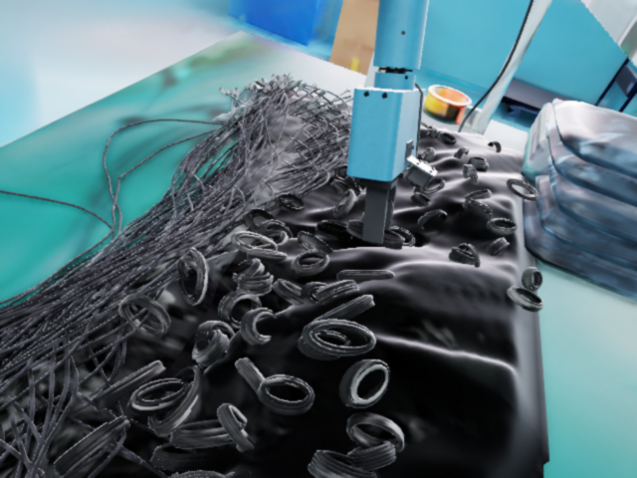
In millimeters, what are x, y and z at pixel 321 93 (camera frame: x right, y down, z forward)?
(8, -332, 1008)

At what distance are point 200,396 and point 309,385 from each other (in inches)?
3.96

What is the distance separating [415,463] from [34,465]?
30.9cm

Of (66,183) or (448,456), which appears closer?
(448,456)

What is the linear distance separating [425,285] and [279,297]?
6.76 inches

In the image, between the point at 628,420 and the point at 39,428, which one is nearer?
the point at 39,428

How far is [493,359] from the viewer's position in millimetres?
502

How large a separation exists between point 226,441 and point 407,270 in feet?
0.909

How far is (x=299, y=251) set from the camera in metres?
0.571

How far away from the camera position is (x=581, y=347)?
0.654m

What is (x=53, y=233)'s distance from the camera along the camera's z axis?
0.598m

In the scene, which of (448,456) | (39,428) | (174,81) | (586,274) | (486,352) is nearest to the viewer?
(39,428)

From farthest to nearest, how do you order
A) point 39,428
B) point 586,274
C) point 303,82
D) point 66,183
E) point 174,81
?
1. point 303,82
2. point 174,81
3. point 586,274
4. point 66,183
5. point 39,428

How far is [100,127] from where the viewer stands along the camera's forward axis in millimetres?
810

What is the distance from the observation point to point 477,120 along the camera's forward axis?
115.7cm

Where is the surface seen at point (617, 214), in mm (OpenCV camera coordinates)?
(497, -41, 735)

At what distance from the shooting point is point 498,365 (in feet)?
1.590

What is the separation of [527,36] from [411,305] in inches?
33.33

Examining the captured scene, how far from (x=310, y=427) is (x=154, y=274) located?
0.788 feet

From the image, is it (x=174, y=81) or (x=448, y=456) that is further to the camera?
(x=174, y=81)

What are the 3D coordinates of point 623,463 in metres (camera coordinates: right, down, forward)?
(0.360, 0.265, 0.522)

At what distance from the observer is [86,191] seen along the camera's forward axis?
2.210 feet

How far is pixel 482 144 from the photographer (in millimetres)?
1067
